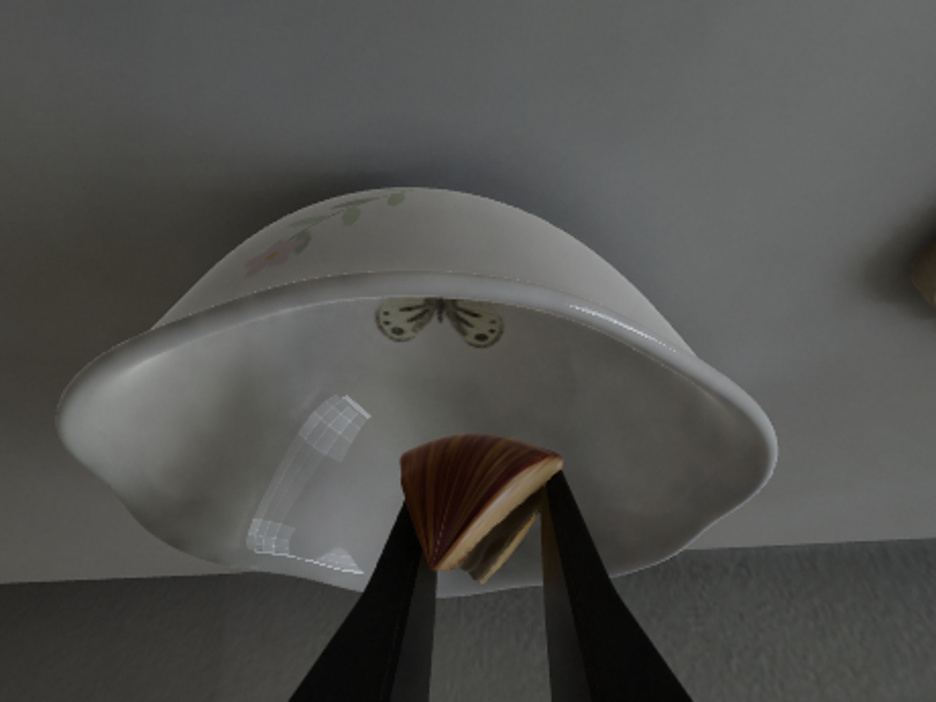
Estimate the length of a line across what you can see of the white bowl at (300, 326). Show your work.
Actual span ≈ 9.0 cm
Opposite edges: (57, 407), (716, 370)
Span in pixels = √((716 - 57)² + (407 - 370)²) = 660 px
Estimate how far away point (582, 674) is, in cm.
6.3
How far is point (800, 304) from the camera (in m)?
0.140
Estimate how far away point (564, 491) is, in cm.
8.8
